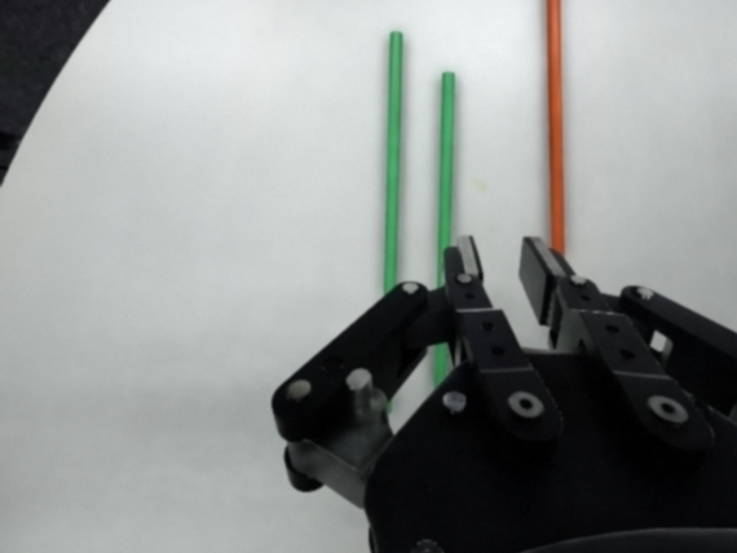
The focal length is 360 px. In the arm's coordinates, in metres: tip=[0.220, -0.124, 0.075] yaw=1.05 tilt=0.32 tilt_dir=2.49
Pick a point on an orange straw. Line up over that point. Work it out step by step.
Orange straw: pixel (556, 25)
Spot straight below the gripper: (469, 240)
Error right in the image ≈ 0.049 m
Error up in the image ≈ 0.133 m
Image right, in the arm's axes = (cos(yaw), sin(yaw)) = (cos(1.05), sin(1.05)) = (0.498, 0.867)
Image up, in the arm's axes = (-sin(yaw), cos(yaw)) = (-0.867, 0.498)
Move = error right * image right + error up * image up = 0.049 * (0.498, 0.867) + 0.133 * (-0.867, 0.498) = (-0.091, 0.109) m
Target = tip + move = (0.220, -0.124) + (-0.091, 0.109) = (0.129, -0.015) m
Length of the move = sqrt((-0.091)^2 + 0.109^2) = 0.142 m
Lined up before moving (within 0.02 m)? 0.142 >= 0.02, so no
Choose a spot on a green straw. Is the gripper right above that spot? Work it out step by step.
Green straw: pixel (446, 173)
Spot straight below the gripper: (469, 240)
Error right in the image ≈ -0.016 m
Error up in the image ≈ 0.043 m
Image right, in the arm's axes = (cos(yaw), sin(yaw)) = (cos(1.05), sin(1.05)) = (0.498, 0.867)
Image up, in the arm's axes = (-sin(yaw), cos(yaw)) = (-0.867, 0.498)
Move = error right * image right + error up * image up = -0.016 * (0.498, 0.867) + 0.043 * (-0.867, 0.498) = (-0.045, 0.008) m
Target = tip + move = (0.220, -0.124) + (-0.045, 0.008) = (0.175, -0.116) m
Length of the move = sqrt((-0.045)^2 + 0.008^2) = 0.046 m
Lined up (within 0.02 m)? 0.046 >= 0.02, so no
